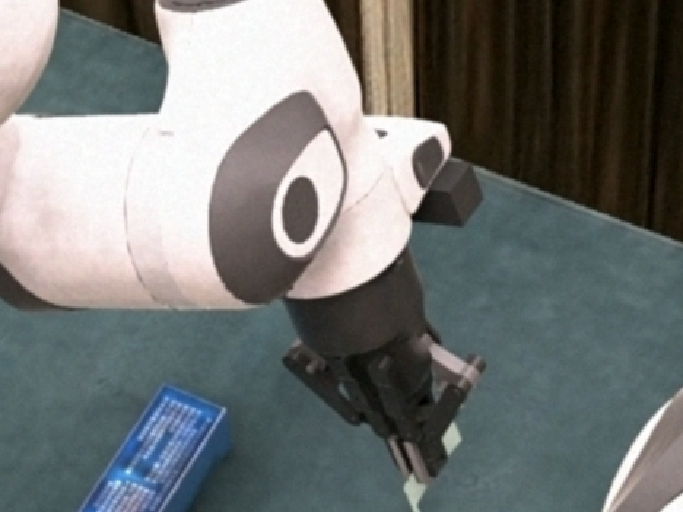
Compute the depth of the long blue carton box seen at (140, 468) in camera coordinates.
=> 4.5 ft.
what depth is the surface at (388, 180) at
=> 3.8 ft.
Now find how far the long blue carton box seen at (140, 468) is from the surface at (412, 132).
=> 1.0 ft.
If I'm looking through this camera, how far away is the surface at (394, 142)?
=> 4.0 ft.
does the surface at (412, 132) sit closer to the lens than the surface at (527, 397) does
(yes/no)
=> Yes.
